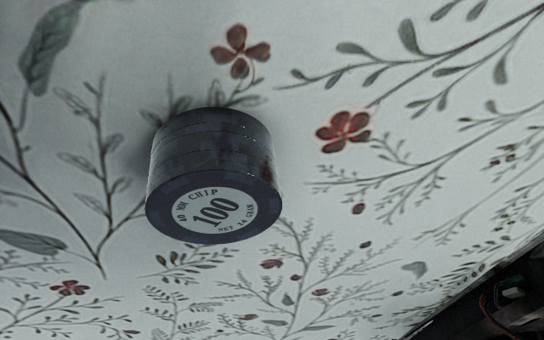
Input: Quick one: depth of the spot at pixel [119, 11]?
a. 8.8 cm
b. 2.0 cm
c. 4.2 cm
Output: a. 8.8 cm
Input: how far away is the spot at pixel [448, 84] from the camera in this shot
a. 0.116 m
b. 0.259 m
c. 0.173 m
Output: a. 0.116 m
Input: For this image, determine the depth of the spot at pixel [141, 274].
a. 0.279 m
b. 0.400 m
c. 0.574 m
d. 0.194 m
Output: d. 0.194 m
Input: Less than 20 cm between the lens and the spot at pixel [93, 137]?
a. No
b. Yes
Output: b. Yes
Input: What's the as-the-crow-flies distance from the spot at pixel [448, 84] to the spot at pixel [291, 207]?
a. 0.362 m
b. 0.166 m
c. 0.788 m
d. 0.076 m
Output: d. 0.076 m
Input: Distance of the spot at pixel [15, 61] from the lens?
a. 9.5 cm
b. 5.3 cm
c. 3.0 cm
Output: a. 9.5 cm
